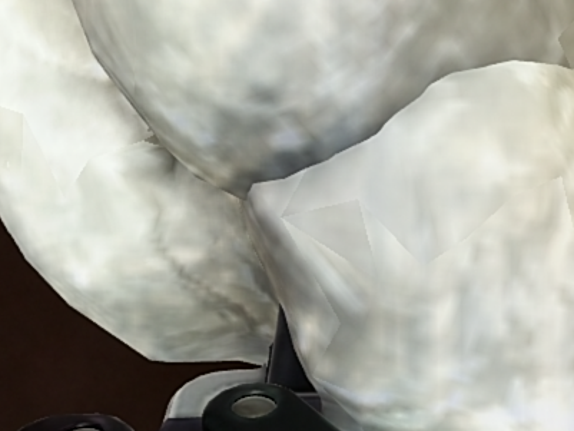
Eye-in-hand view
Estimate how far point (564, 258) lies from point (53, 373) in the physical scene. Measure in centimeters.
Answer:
16.3 centimeters.
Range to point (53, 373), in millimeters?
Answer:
248 millimeters.
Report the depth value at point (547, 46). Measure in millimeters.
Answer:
117 millimeters.
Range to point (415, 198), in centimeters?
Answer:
10.9 centimeters.
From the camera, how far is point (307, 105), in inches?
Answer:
4.2 inches.
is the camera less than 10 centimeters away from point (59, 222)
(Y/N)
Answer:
N.
